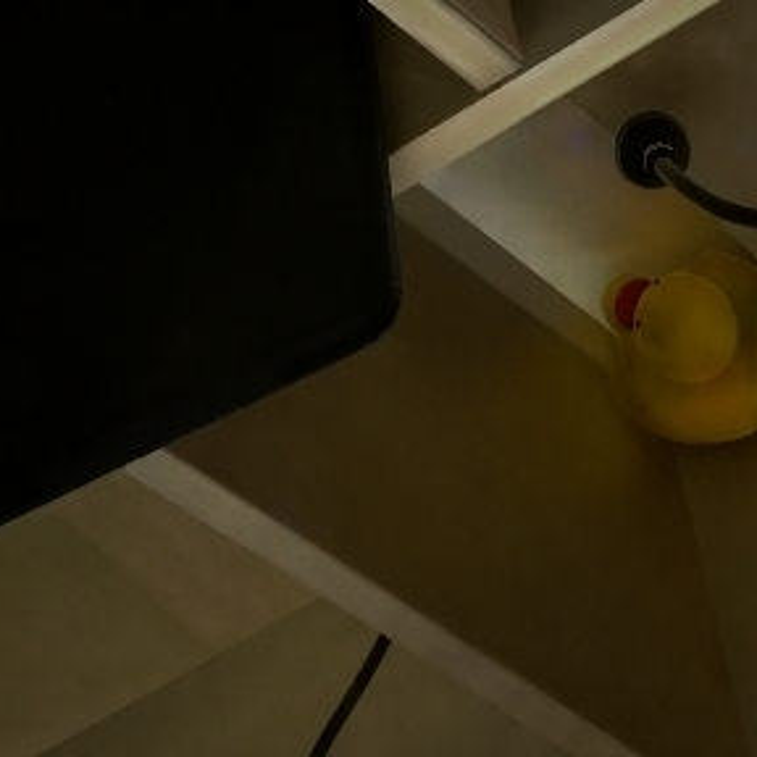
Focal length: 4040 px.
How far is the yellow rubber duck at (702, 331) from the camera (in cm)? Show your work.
Physical size ≈ 7.9 cm
Endpoints: (685, 268), (733, 441)
Size in the image = √((733 - 685)² + (441 - 268)²) = 180 px
Depth = focal length · physical size / size in the image = 4040 · 7.9 / 180 = 177.3 cm
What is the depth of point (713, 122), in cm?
164.4
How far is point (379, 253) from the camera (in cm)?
124.1
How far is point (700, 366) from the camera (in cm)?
171.0
